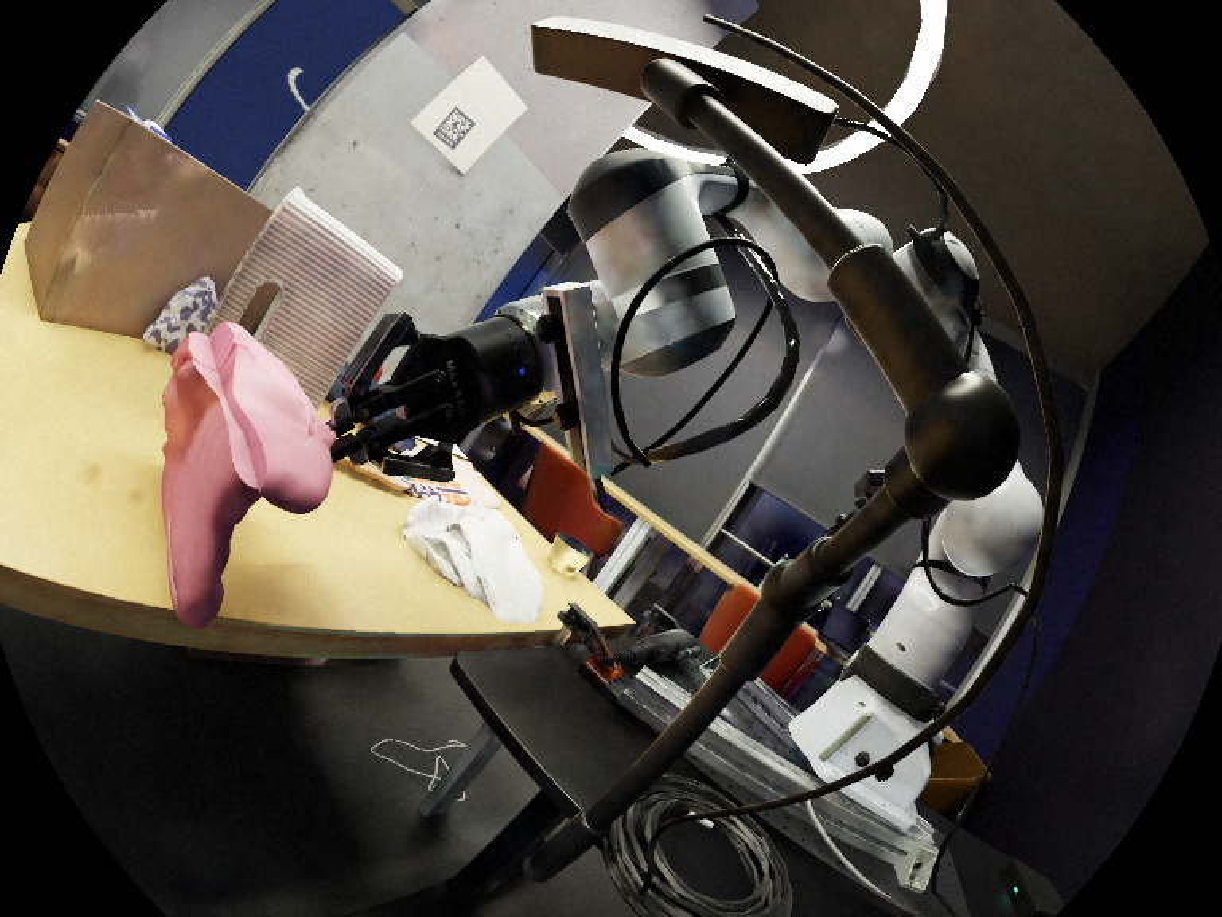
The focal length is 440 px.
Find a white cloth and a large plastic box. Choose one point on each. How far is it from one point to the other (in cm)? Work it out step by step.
White cloth: pixel (471, 545), depth ≈ 52.8 cm
Large plastic box: pixel (320, 323), depth ≈ 37.2 cm
Offset across the image ≈ 27.8 cm
Depth offset = 52.8 - 37.2 = 15.6 cm
Distance = sqrt(offset across the image^2 + depth offset^2) = sqrt(27.8^2 + 15.6^2) = 31.9 cm
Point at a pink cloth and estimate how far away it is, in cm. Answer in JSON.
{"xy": [209, 476], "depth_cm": 15.7}
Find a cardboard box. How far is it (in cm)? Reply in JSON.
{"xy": [217, 223], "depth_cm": 39.1}
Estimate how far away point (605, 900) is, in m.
0.72
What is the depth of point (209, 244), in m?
0.40
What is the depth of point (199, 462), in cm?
17.3
